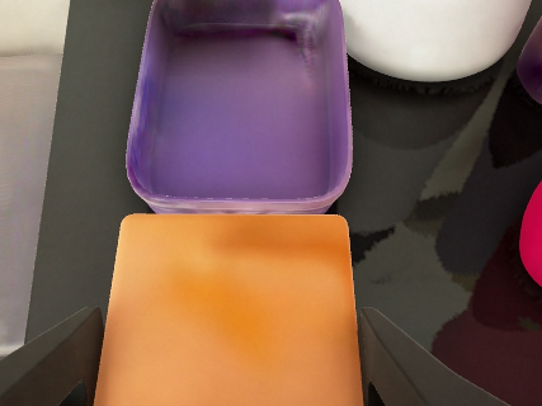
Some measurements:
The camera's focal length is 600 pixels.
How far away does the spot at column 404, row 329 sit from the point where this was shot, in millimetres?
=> Roughly 194 millimetres
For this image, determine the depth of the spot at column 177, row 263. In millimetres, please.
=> Roughly 126 millimetres
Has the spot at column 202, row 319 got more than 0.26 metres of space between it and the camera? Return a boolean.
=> False
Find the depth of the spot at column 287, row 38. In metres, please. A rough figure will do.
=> Roughly 0.26 metres
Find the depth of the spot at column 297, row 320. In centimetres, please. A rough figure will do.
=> Roughly 12 centimetres
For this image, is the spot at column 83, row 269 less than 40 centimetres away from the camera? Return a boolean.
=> True
